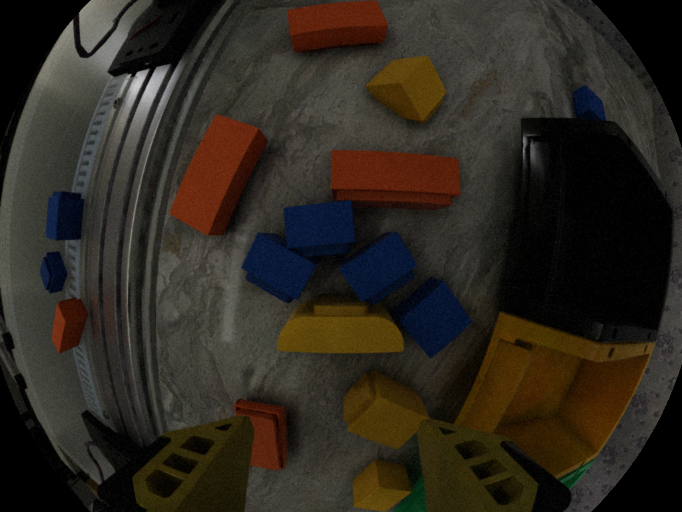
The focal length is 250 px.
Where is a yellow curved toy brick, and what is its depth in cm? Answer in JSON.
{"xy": [341, 319], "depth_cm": 11.4}
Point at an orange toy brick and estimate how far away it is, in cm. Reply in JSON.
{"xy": [226, 155], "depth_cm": 11.5}
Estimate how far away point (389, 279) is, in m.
0.112
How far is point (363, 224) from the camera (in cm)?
14.2
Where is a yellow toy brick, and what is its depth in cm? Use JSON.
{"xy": [377, 394], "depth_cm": 12.2}
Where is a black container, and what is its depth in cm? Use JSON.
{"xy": [567, 224], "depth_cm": 13.8}
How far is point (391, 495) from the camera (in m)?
0.125
